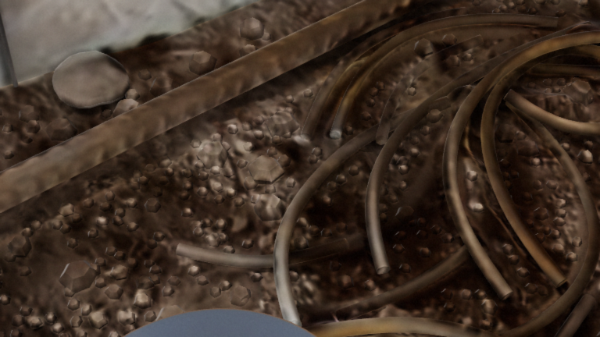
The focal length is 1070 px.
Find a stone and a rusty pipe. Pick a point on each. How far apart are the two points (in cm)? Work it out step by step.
Stone: pixel (83, 70), depth ~ 62.5 cm
Rusty pipe: pixel (144, 129), depth ~ 57.6 cm
Difference in the image plane ~ 5.6 cm
Depth difference = 62.5 - 57.6 = 4.9 cm
Straight-line distance = sqrt(difference in the image plane**2 + depth difference**2) = sqrt(5.6**2 + 4.9**2) = 7.4 cm
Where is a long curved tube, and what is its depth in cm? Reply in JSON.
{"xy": [559, 43], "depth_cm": 63.7}
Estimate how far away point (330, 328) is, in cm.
49.5
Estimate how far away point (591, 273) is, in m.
0.543
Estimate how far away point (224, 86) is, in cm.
60.1
